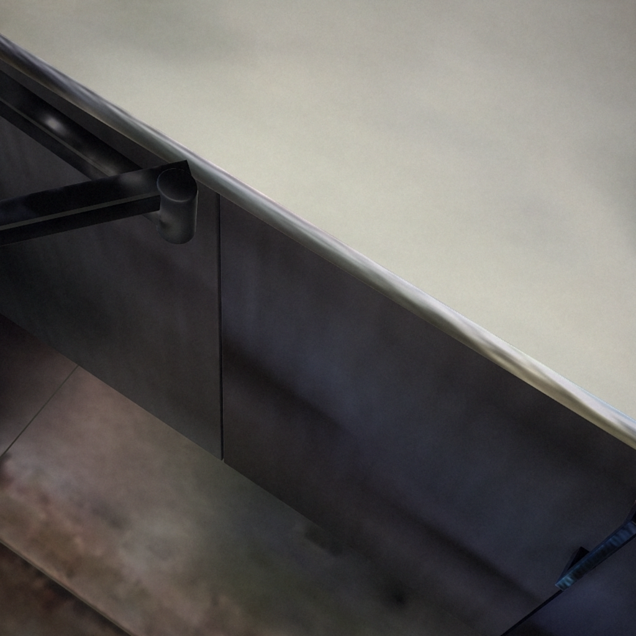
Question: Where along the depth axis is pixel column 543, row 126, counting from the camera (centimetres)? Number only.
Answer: 87.4

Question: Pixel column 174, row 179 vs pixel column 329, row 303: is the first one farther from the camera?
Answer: No.

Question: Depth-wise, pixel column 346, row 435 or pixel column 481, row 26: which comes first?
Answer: pixel column 481, row 26

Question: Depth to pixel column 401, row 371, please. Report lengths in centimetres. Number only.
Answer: 95.9

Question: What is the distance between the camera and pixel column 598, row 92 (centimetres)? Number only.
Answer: 89.2

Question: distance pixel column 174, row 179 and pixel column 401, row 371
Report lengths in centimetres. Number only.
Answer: 40.1

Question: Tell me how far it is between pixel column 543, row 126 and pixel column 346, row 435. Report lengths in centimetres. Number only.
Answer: 42.3

